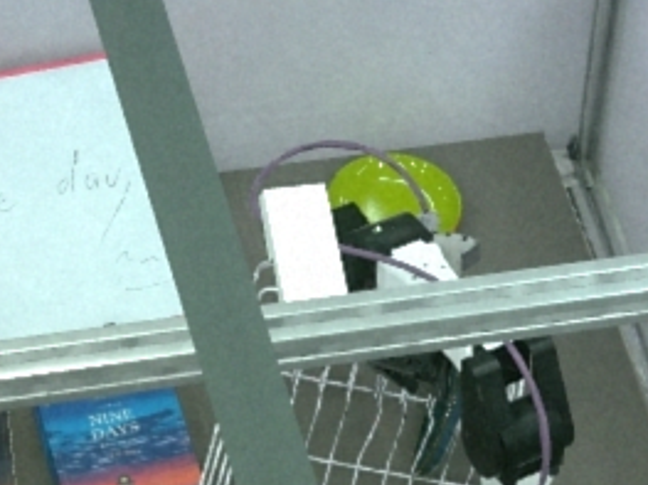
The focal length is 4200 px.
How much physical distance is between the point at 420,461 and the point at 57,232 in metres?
0.466

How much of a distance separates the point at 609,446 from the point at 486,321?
1.241 m

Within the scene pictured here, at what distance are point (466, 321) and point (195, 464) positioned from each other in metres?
1.165

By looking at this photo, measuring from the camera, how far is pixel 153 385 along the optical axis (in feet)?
10.714

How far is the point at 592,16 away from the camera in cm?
470.1

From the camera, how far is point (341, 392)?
4.546m

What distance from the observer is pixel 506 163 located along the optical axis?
4.792 meters

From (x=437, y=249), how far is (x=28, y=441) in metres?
0.599

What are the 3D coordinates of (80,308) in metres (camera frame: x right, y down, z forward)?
(-0.264, 0.072, 4.543)

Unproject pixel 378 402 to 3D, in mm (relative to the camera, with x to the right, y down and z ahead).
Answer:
(57, 170, 4447)

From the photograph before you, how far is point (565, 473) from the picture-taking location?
448.9cm

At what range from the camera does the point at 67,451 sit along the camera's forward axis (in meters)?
4.433

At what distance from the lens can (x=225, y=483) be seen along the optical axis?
441.5cm

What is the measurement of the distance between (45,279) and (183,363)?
129.9cm

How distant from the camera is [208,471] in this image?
446.0 centimetres

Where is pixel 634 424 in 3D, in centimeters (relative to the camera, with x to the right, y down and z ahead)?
(33.6, 19.7, 454.1)

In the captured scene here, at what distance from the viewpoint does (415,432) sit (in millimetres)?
4515

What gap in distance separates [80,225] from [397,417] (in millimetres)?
402
